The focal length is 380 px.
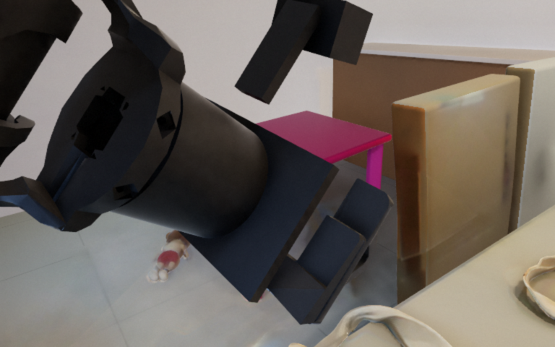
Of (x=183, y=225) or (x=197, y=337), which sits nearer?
(x=183, y=225)

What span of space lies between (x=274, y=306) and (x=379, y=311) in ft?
4.007

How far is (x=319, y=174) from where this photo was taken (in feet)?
0.508

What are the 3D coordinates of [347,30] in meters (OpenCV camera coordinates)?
(0.031, -0.064, 0.169)

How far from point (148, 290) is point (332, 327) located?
77.2 centimetres

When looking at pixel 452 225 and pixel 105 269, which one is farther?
pixel 105 269

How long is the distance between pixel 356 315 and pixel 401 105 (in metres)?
0.344

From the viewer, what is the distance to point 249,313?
143.7 cm

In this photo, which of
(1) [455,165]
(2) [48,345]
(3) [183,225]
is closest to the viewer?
(3) [183,225]

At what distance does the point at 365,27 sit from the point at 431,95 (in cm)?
46.9

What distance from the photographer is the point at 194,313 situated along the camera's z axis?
1450 millimetres

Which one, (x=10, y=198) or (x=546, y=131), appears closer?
(x=10, y=198)

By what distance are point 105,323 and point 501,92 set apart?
146.6 cm

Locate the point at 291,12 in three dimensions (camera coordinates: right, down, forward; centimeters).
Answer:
(0.6, -7.4, 17.4)

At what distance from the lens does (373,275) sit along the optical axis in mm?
1611

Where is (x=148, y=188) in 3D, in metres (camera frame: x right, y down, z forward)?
(-0.043, 0.005, 0.126)

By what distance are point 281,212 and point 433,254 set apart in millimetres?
544

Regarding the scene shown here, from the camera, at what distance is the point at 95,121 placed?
14.4cm

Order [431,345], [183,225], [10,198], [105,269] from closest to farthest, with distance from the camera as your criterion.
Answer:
[10,198] → [183,225] → [431,345] → [105,269]

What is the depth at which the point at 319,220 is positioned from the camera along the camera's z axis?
6.719 ft

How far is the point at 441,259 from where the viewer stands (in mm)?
650

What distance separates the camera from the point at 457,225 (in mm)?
668

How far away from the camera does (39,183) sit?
0.454ft
